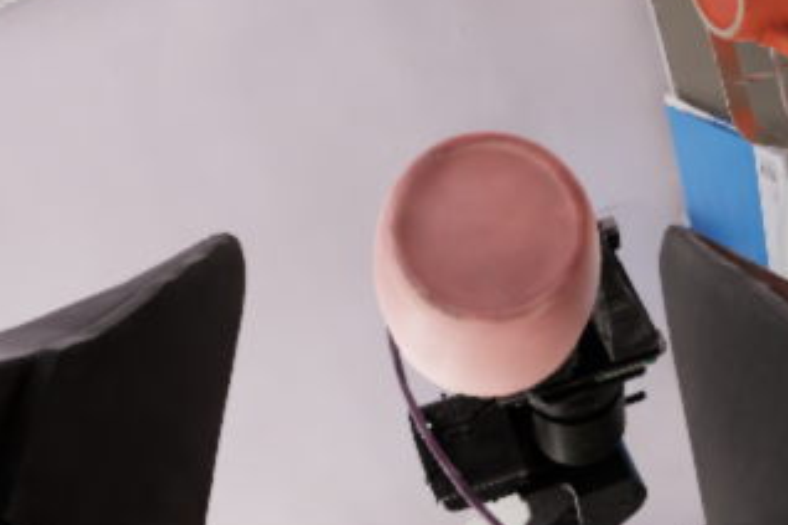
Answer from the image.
the pink cup seen at 516,298 width across - 2 inches
